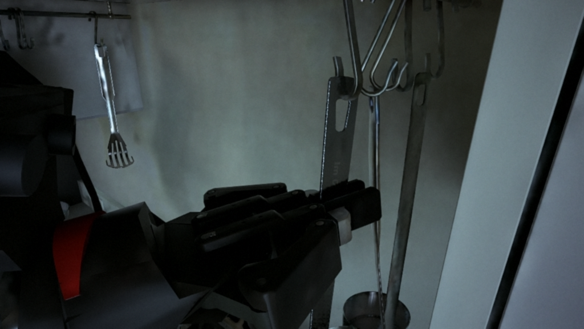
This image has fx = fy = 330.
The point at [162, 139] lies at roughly 89.1 cm from the camera.
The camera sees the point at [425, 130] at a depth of 44.3 cm.
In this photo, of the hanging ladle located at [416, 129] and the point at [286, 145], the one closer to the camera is the hanging ladle located at [416, 129].
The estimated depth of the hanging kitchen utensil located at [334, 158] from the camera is 19.4 cm.
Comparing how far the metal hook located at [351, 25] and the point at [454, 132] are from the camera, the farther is the point at [454, 132].
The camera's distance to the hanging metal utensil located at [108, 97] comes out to 76.8 cm.
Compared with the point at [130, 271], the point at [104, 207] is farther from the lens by 114.6 cm.
